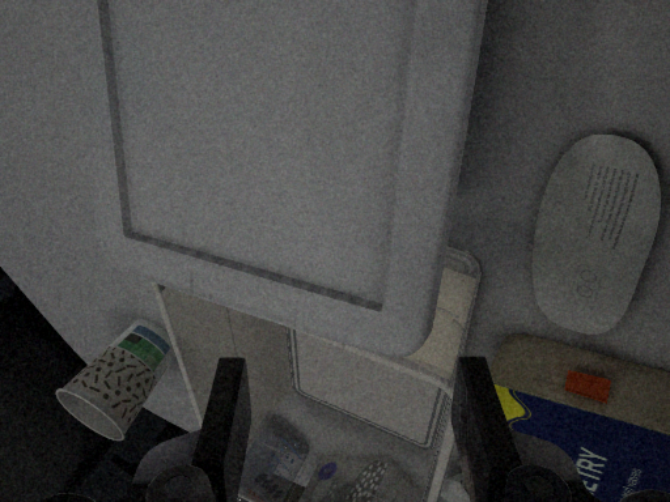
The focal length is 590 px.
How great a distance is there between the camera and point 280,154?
0.903ft

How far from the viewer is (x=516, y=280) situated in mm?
387

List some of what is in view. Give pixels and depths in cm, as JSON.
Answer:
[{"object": "paper cup", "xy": [109, 395], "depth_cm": 61.1}]

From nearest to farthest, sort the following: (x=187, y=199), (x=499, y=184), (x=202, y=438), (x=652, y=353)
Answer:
(x=202, y=438) → (x=187, y=199) → (x=499, y=184) → (x=652, y=353)

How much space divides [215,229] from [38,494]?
1415 mm

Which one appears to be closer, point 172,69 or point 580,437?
point 172,69

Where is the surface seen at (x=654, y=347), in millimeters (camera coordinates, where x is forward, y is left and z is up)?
(372, -201, -61)

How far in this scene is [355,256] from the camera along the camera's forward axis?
0.278 meters

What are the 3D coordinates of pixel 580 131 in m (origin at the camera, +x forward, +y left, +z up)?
(0.299, -0.124, 0.061)

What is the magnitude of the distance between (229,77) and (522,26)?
0.139 meters

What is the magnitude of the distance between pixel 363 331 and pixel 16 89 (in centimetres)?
38.9

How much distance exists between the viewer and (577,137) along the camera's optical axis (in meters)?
0.302

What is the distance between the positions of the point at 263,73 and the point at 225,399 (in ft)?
0.560

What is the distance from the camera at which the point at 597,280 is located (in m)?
0.352

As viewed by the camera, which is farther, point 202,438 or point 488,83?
point 488,83

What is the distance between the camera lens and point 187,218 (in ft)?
1.037

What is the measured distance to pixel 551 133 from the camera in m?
0.307

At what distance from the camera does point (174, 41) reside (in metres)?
0.277
